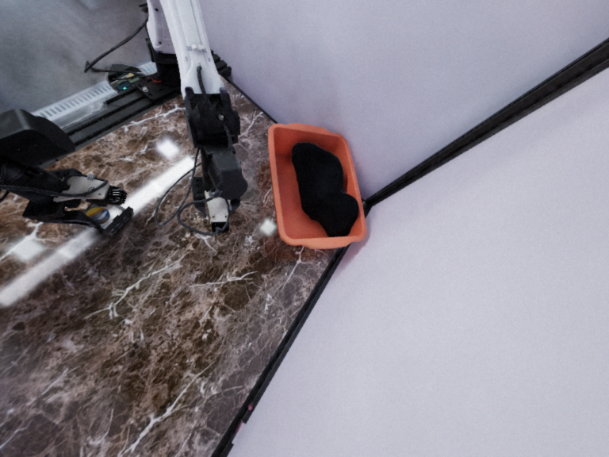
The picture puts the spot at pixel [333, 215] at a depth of 0.659 metres.
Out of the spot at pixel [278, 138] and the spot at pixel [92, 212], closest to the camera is the spot at pixel [92, 212].
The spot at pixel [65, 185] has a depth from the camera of 0.390 metres.
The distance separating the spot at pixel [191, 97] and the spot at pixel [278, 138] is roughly 0.369 metres.
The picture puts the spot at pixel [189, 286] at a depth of 0.528 metres.
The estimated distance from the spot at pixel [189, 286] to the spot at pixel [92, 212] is 0.273 metres.
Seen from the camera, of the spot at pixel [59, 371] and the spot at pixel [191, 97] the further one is the spot at pixel [59, 371].
